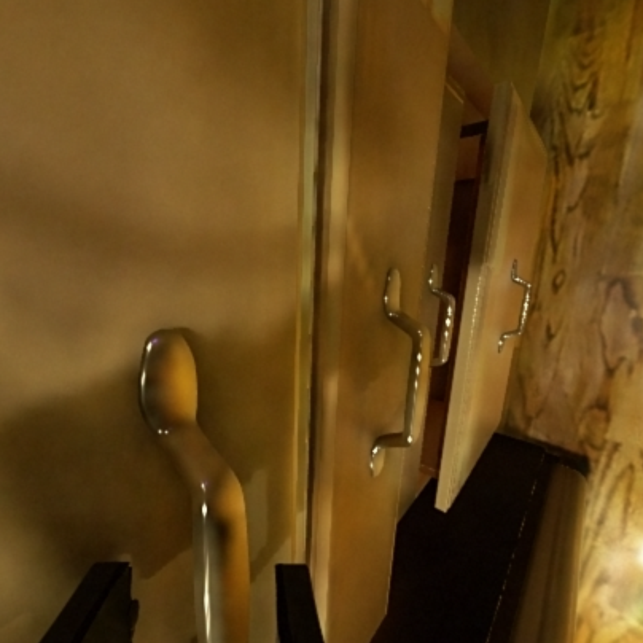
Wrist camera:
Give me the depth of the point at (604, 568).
71.0 cm
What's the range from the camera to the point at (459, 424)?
41.7 cm
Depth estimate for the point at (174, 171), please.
7.1 cm
